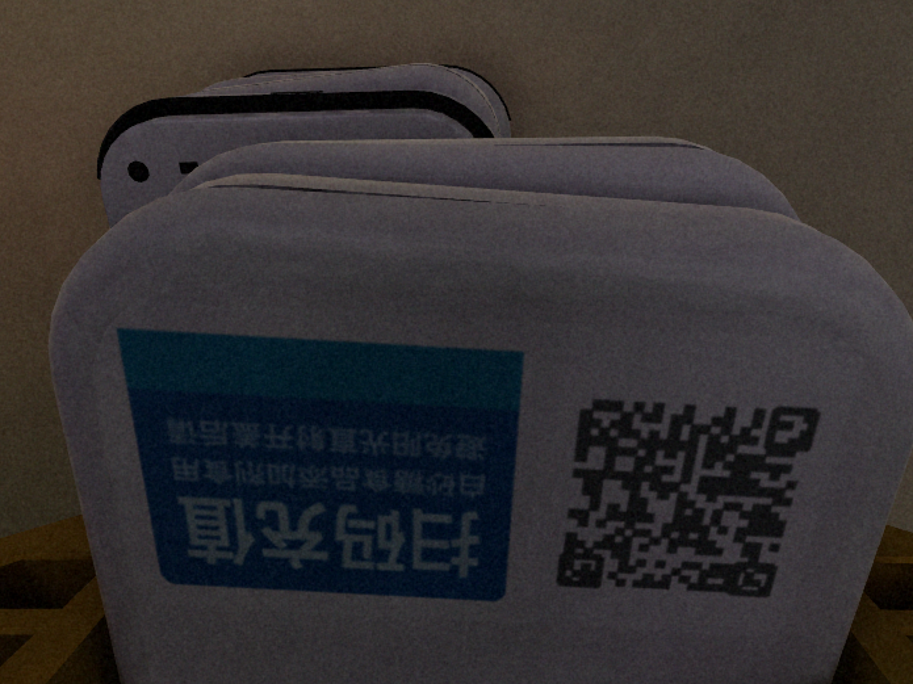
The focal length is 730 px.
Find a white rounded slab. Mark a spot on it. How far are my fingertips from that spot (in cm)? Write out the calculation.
Where the fingertips would meet: pixel (481, 507), depth ≈ 9.7 cm
White rounded slab: pixel (373, 549), depth ≈ 5.2 cm
Forward = object depth - fingertip depth = 5.2 - 9.7 = -4.5 cm
Right of the fingertips ≈ -0.7 cm
Down from the fingertips ≈ -0.5 cm
Distance = √(forward² + right² + down²) = √((-4.5)² + (-0.7)² + (-0.5)²) = 4.6 cm
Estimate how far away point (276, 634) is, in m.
0.055
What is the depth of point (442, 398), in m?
0.046
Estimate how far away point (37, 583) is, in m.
0.074
